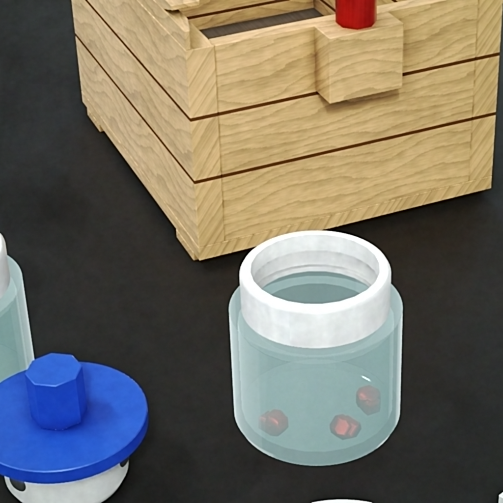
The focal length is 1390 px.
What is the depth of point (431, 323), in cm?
50.6
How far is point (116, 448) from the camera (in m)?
0.413
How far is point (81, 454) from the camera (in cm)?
41.1
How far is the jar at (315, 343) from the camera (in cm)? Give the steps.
Actual span ≈ 7.5 cm
Endpoints: (315, 230), (315, 465)
Apparent span = 465 − 230 = 235 px
Distance = focal length × actual span / apparent span = 1390 × 7.5 / 235 = 44.4 cm
